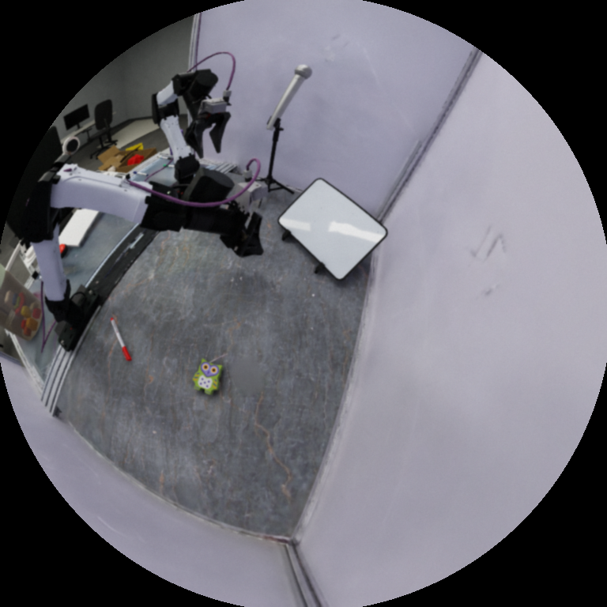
viewer distance to the green owl toy block at pixel (209, 381):
405 millimetres
viewer distance to the whiteboard at pixel (338, 244):
599 millimetres
viewer distance to the spot at (91, 336):
376 millimetres
